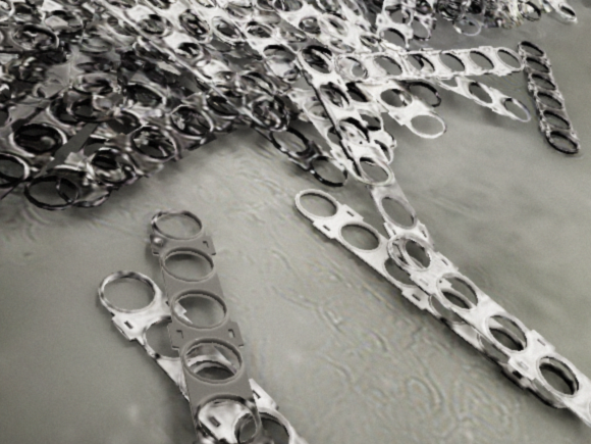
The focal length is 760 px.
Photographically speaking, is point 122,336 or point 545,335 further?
point 545,335

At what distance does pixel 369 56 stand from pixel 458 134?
54 mm

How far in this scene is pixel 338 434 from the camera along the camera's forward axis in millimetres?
204

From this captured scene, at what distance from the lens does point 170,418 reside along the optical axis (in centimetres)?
19.3

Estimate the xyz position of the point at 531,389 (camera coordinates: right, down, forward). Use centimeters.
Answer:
(7.3, 5.1, 23.3)

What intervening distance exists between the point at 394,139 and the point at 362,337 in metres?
0.114

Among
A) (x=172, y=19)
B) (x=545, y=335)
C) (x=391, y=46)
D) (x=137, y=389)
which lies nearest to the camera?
(x=137, y=389)

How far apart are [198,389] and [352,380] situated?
0.051m

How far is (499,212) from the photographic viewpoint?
0.308 metres

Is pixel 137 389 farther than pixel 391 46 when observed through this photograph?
No

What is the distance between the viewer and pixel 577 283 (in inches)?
11.26

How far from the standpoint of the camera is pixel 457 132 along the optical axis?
348mm

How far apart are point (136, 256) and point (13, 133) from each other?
0.059m

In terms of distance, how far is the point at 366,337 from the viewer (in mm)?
234

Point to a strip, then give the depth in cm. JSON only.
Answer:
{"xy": [135, 319], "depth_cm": 21.1}

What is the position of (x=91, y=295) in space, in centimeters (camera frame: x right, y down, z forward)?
(-5.8, 2.1, 21.6)

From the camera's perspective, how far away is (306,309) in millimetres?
236

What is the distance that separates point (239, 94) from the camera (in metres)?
0.292
